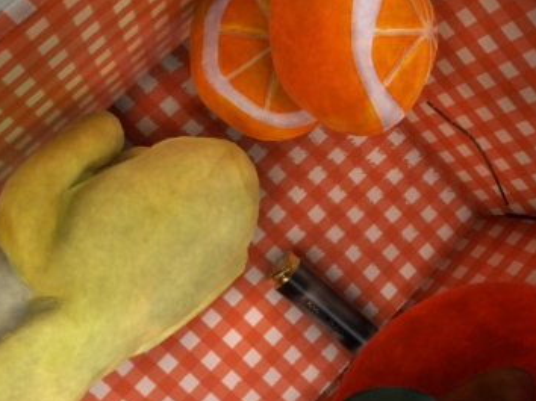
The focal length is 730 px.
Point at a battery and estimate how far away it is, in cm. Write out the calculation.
Location: (324, 309)
Edge pixels: (308, 317), (334, 287)
Size in pixels = √((334 − 308)² + (317 − 287)²) = 40 px
True size ≈ 1.4 cm
Distance = focal length × true size / size in pixels = 730 × 1.4 / 40 = 25.5 cm
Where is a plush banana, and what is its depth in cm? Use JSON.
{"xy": [134, 227], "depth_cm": 20.2}
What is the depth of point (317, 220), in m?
0.27
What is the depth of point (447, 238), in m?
0.29
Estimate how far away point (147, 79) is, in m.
0.25
